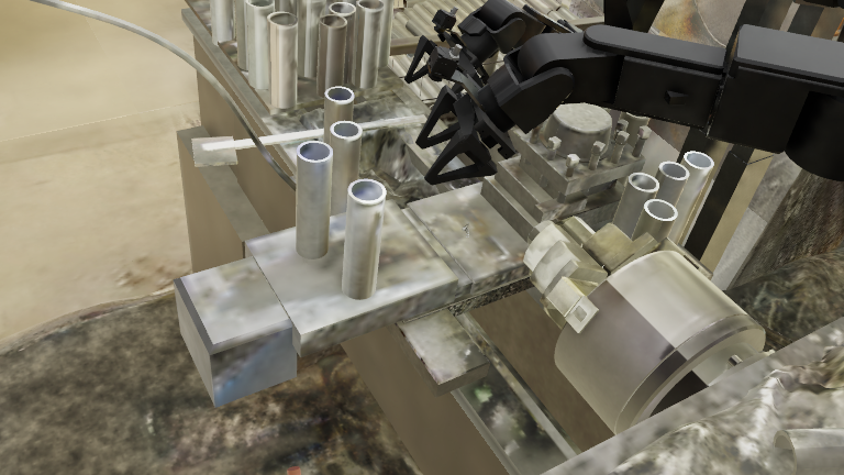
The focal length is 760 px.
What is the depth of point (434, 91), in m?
2.446
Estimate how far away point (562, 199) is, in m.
1.084
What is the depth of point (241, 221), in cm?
166.8
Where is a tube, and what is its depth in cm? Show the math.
Position in the image: (368, 231)
Edges: (345, 238), (381, 240)
Size in the image = sqrt((381 - 345)^2 + (240 - 238)^2) = 36 px
Real size ≈ 4.5 cm
Depth = focal length * real size / size in the image = 760 * 4.5 / 36 = 95.0 cm
